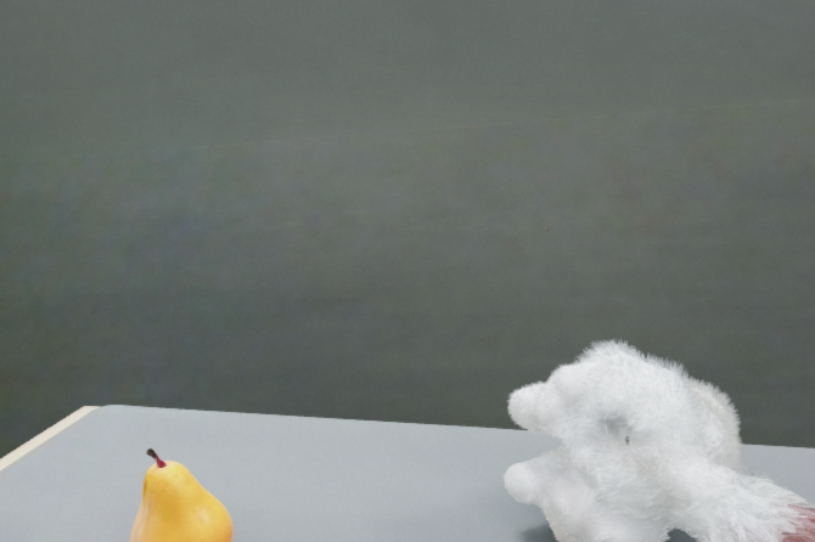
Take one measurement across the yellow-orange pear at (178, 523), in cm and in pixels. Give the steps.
Real size ~ 6.7 cm
Edge pixels: (136, 516), (233, 534)
Size in the image = sqrt((233 - 136)**2 + (534 - 516)**2) = 99 px
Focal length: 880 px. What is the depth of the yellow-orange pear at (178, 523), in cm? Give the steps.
Depth = focal length * real size / size in the image = 880 * 6.7 / 99 = 59.6 cm
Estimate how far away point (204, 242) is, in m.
1.04
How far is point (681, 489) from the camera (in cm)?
56.3
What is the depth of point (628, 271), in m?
0.94
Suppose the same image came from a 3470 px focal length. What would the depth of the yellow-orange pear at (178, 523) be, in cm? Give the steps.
Depth = focal length * real size / size in the image = 3470 * 6.7 / 99 = 234.8 cm
